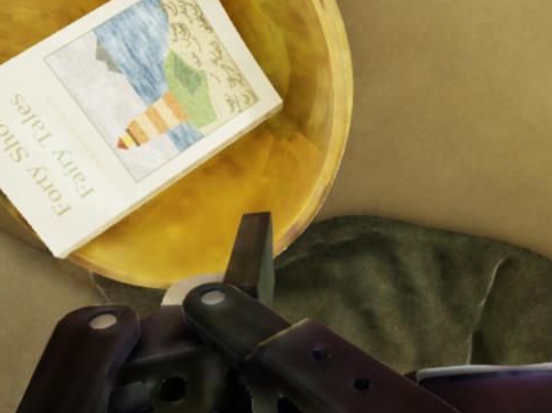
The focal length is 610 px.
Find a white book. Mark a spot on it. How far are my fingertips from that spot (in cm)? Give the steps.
Where the fingertips would meet: pixel (424, 218), depth ≈ 17.2 cm
White book: pixel (157, 68), depth ≈ 43.1 cm
Forward = object depth - fingertip depth = 43.1 - 17.2 = 25.9 cm
Right of the fingertips ≈ -15.6 cm
Down from the fingertips ≈ -7.4 cm
Total distance = sqrt(forward^2 + right^2 + down^2) = sqrt(25.9^2 + (-15.6)^2 + (-7.4)^2) = 31.1 cm
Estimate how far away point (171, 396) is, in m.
0.109
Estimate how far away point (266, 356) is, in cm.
9.0
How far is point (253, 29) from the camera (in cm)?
47.8
